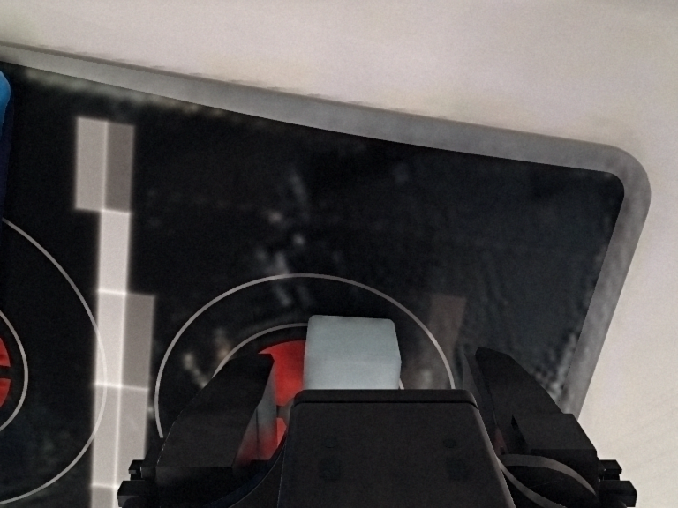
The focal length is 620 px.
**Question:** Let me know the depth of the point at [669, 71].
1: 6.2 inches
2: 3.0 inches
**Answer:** 1: 6.2 inches

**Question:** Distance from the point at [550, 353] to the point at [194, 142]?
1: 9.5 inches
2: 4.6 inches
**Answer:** 2: 4.6 inches

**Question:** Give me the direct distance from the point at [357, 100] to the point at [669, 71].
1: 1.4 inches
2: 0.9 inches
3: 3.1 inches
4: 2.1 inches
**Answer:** 3: 3.1 inches

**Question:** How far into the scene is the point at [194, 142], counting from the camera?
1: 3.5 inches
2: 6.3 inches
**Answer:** 2: 6.3 inches

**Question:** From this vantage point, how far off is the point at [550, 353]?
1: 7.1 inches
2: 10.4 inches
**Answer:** 1: 7.1 inches

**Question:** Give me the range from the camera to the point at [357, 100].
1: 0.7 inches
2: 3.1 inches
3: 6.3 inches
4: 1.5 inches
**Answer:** 3: 6.3 inches

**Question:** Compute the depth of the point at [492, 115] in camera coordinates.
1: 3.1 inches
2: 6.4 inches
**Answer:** 2: 6.4 inches

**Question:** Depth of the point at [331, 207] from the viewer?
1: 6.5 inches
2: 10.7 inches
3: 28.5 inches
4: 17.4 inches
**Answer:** 1: 6.5 inches

